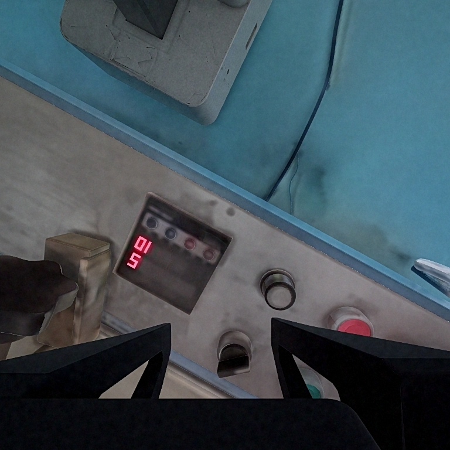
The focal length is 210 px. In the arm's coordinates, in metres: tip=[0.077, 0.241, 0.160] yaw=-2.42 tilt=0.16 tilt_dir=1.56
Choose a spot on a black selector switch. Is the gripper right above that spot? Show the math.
Black selector switch: pixel (237, 354)
Going straight down, the gripper lands at: (231, 278)
Offset right in the image ≈ 0.006 m
Offset up in the image ≈ -0.056 m
Image right, in the arm's axes = (cos(yaw), sin(yaw)) = (cos(-2.42), sin(-2.42)) = (-0.751, -0.661)
Image up, in the arm's axes = (-sin(yaw), cos(yaw)) = (0.661, -0.751)
Move = offset right × image right + offset up × image up = 0.006 × (-0.751, -0.661) + (-0.056) × (0.661, -0.751) = (-0.042, 0.038) m
Target = tip + move = (0.077, 0.241) + (-0.042, 0.038) = (0.035, 0.279) m
Length of the move = √((-0.042)² + 0.038²) = 0.057 m
Lined up (within 0.02 m)? 0.057 ≥ 0.02, so no
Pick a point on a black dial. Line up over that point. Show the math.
Black dial: pixel (273, 294)
Going straight down, the gripper lands at: (231, 278)
Offset right in the image ≈ 0.031 m
Offset up in the image ≈ -0.002 m
Image right, in the arm's axes = (cos(yaw), sin(yaw)) = (cos(-2.42), sin(-2.42)) = (-0.751, -0.661)
Image up, in the arm's axes = (-sin(yaw), cos(yaw)) = (0.661, -0.751)
Move = offset right × image right + offset up × image up = 0.031 × (-0.751, -0.661) + (-0.002) × (0.661, -0.751) = (-0.025, -0.019) m
Target = tip + move = (0.077, 0.241) + (-0.025, -0.019) = (0.052, 0.222) m
Length of the move = √((-0.025)² + (-0.019)²) = 0.031 m
Lined up to begin with (within 0.02 m)? 0.031 ≥ 0.02, so no
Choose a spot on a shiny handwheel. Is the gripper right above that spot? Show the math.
Shiny handwheel: pixel (435, 272)
Going straight down, the gripper lands at: (231, 278)
Offset right in the image ≈ 0.259 m
Offset up in the image ≈ -0.036 m (as if seen from straight overhead; perspective puts the point's pixel above the landing spot)
Image right, in the arm's axes = (cos(yaw), sin(yaw)) = (cos(-2.42), sin(-2.42)) = (-0.751, -0.661)
Image up, in the arm's axes = (-sin(yaw), cos(yaw)) = (0.661, -0.751)
Move = offset right × image right + offset up × image up = 0.259 × (-0.751, -0.661) + (-0.036) × (0.661, -0.751) = (-0.218, -0.144) m
Target = tip + move = (0.077, 0.241) + (-0.218, -0.144) = (-0.141, 0.097) m
Length of the move = √((-0.218)² + (-0.144)²) = 0.261 m
Lined up (within 0.02 m)? 0.261 ≥ 0.02, so no
